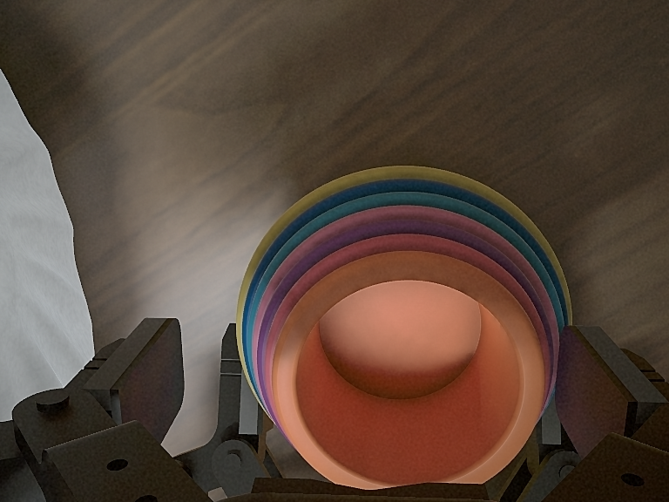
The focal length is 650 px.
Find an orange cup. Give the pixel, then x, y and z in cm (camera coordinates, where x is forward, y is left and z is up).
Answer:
[345,359], at (17.8, -0.3, -3.0)

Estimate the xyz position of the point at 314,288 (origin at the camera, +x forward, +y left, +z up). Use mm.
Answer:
(136, 4, -8)

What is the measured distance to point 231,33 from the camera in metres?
0.194

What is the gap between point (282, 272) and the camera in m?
0.150

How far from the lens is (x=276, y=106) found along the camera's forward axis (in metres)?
0.199

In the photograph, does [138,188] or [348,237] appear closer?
[348,237]

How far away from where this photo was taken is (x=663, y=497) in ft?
0.240

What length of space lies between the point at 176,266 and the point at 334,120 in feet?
0.232

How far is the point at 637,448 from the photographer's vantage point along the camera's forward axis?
0.271ft

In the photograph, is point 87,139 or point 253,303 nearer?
point 253,303

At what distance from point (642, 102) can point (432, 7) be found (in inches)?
2.70

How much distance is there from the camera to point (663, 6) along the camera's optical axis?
0.609ft

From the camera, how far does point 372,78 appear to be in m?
0.195

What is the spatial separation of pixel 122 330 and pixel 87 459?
0.148m

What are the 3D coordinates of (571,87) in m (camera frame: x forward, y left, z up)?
(0.193, -0.071, 0.049)

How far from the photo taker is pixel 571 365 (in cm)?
13.6

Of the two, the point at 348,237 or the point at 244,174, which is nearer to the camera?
the point at 348,237

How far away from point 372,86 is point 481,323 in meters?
0.078
